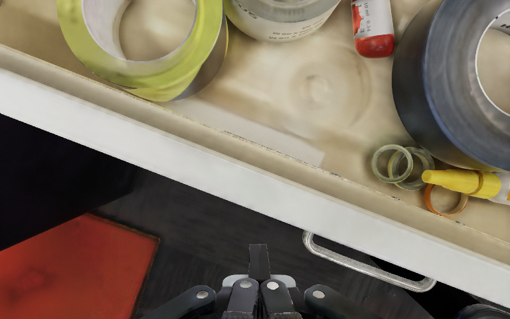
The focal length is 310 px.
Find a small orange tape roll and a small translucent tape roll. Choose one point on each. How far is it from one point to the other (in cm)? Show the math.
Small orange tape roll: pixel (429, 186), depth ≈ 25.5 cm
Small translucent tape roll: pixel (396, 181), depth ≈ 24.4 cm
Gap in the image plane ≈ 3.3 cm
Depth gap = 25.5 - 24.4 = 1.1 cm
Total distance = sqrt(gap in the image plane^2 + depth gap^2) = sqrt(3.3^2 + 1.1^2) = 3.5 cm
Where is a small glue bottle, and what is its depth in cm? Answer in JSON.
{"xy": [367, 14], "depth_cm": 22.4}
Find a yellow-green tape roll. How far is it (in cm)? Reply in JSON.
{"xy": [89, 41], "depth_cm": 19.9}
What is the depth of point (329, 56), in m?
0.25
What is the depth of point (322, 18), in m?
0.21
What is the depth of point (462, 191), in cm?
23.5
